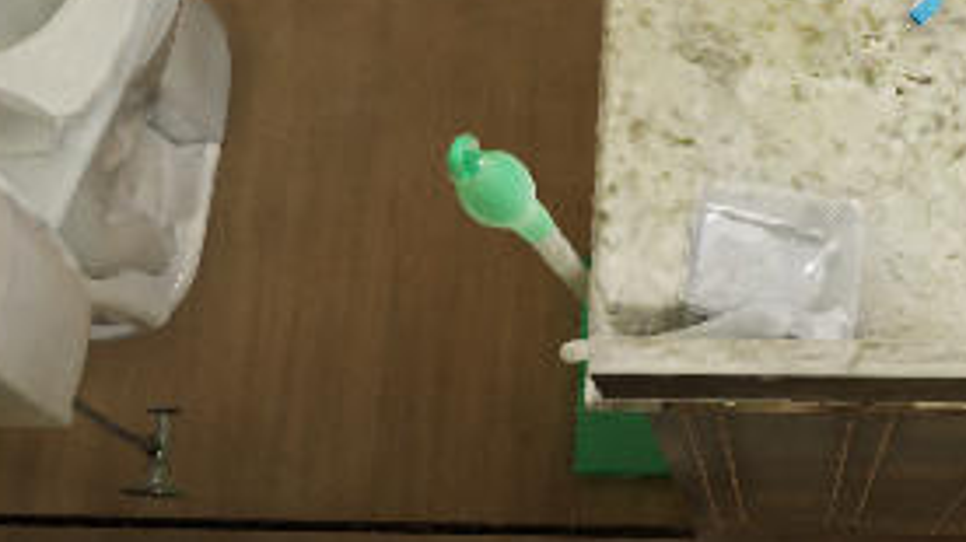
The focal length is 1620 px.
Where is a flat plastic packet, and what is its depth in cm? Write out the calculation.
Pixel: (771, 264)
Endpoints: (686, 248), (860, 275)
Span in the image = √((860 − 686)² + (275 − 248)²) = 176 px
Actual span ≈ 10.8 cm
Distance from the camera = focal length × actual span ÷ span in the image = 1620 × 10.8 ÷ 176 = 99.4 cm
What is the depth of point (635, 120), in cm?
104.5
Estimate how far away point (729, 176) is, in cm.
102.8
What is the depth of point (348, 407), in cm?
183.8
